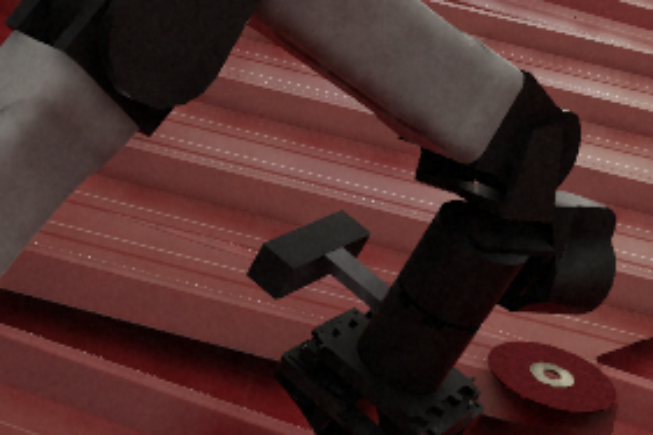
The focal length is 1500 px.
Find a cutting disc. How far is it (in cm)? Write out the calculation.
Pixel: (598, 394)
Opposite edges: (488, 356), (615, 398)
Size in the image = sqrt((615 - 488)^2 + (398 - 356)^2) = 134 px
True size: about 10.4 cm
Depth = focal length * true size / size in the image = 1500 * 10.4 / 134 = 116.4 cm
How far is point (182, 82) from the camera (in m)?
0.68
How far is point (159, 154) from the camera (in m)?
1.44
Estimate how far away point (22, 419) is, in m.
1.11
